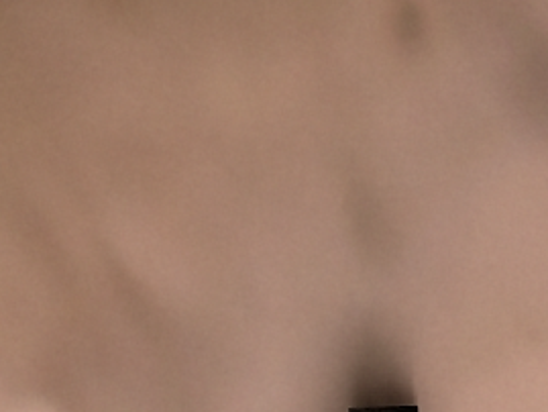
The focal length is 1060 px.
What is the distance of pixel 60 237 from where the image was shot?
139mm

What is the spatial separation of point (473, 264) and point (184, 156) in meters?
0.039

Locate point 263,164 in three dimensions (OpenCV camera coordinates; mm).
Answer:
(-1, -5, 135)

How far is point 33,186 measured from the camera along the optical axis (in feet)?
0.453

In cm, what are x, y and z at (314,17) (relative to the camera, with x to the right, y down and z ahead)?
(0.5, -2.3, 13.1)

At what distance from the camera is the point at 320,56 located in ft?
0.431

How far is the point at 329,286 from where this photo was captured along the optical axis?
13.7cm

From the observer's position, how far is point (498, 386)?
0.138m

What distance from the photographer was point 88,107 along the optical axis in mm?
135

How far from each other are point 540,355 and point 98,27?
70 millimetres

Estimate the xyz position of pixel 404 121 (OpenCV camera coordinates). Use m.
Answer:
(0.016, -0.011, 0.132)

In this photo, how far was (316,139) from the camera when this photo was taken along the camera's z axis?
0.438 feet

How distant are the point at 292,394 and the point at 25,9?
5.9 centimetres

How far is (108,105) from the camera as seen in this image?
135 millimetres

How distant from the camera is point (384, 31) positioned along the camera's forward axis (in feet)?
0.427
